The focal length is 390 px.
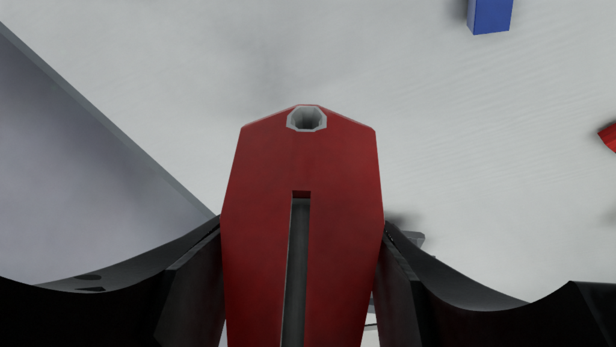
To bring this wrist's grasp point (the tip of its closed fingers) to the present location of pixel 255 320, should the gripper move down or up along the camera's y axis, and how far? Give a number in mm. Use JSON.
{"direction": "down", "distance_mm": 22}

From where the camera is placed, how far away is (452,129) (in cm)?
21.9

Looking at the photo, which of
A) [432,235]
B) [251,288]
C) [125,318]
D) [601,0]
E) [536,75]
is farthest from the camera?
[432,235]

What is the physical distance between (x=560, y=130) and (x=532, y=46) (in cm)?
6.1

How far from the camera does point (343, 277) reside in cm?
10.2

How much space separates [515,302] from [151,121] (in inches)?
8.43

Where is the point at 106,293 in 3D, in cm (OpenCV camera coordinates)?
(-3.3, 2.0, 6.4)

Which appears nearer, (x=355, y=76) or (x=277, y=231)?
(x=277, y=231)

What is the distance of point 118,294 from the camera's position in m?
0.07

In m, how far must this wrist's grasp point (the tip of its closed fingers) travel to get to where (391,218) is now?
0.15

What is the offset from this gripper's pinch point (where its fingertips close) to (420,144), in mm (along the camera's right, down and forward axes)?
(68, -31, 85)

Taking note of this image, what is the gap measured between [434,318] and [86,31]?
201mm

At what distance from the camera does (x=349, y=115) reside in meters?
0.22

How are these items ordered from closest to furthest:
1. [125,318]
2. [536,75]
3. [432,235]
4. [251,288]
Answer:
[125,318] < [251,288] < [536,75] < [432,235]

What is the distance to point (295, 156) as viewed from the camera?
121 millimetres

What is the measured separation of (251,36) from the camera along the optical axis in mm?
186

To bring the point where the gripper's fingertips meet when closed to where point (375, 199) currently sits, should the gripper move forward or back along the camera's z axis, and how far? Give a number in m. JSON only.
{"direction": "back", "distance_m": 0.022}

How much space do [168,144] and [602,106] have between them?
0.25 m

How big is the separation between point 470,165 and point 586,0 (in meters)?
0.10

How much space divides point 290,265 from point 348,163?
39mm

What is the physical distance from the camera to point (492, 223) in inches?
11.01

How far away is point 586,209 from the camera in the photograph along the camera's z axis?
26.1 centimetres

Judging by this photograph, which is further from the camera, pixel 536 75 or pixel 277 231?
pixel 536 75

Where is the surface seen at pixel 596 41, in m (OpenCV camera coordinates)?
(0.131, -0.060, 0.176)

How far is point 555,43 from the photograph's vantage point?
178mm

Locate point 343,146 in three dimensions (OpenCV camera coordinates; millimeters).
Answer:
(12, -9, 131)

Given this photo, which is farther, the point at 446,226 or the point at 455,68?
the point at 446,226
